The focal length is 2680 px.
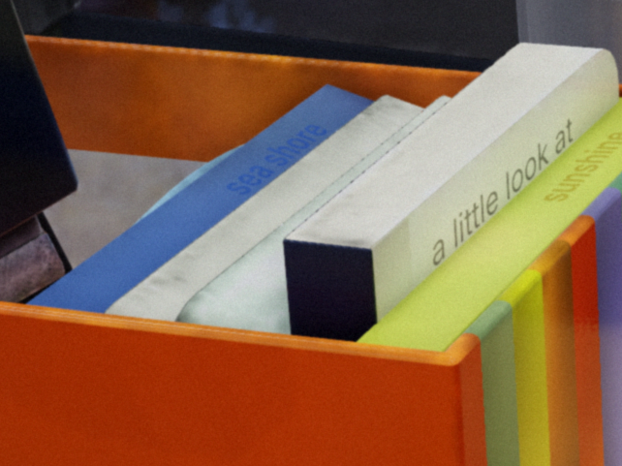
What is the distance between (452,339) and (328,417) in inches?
0.75

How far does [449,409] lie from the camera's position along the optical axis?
335 millimetres

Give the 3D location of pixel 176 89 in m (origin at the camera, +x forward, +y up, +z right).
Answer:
(0.460, 0.025, -0.023)

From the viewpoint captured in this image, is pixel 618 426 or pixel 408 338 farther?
pixel 618 426

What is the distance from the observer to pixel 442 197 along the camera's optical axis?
36.3 cm

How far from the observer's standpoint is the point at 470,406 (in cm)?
33.8

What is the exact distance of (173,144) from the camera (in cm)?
46.5

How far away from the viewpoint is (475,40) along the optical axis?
76.7 cm

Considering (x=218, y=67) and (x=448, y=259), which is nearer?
(x=448, y=259)

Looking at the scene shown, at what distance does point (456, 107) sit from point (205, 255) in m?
0.04

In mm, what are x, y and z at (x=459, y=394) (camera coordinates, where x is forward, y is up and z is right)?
(334, -20, 19)

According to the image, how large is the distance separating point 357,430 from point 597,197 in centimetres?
6.0

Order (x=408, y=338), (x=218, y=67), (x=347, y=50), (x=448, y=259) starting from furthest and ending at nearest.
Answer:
(x=347, y=50) > (x=218, y=67) > (x=448, y=259) > (x=408, y=338)

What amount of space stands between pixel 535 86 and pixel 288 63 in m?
0.06

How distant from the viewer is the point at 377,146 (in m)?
0.42

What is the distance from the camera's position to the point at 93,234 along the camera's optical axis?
48.0cm

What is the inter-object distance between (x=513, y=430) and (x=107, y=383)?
5.4 cm

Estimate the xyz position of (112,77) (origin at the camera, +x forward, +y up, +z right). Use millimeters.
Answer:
(465, 27, -34)

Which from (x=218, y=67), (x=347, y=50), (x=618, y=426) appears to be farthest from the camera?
(x=347, y=50)

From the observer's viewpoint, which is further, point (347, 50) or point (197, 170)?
point (347, 50)

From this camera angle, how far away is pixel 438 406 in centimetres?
33.5

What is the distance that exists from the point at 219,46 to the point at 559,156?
40.2 cm

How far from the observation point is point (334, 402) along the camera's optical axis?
34.2cm
